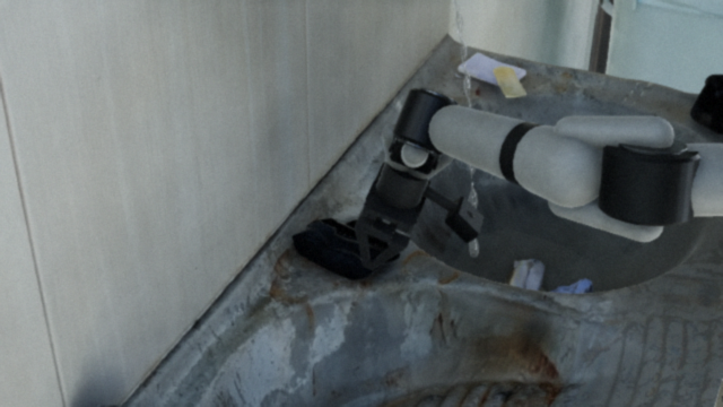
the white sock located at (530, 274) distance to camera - 1.81 m.
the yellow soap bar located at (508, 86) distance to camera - 1.86 m.
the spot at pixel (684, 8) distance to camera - 2.31 m.
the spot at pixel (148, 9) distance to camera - 1.11 m.
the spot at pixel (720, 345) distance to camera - 1.37 m.
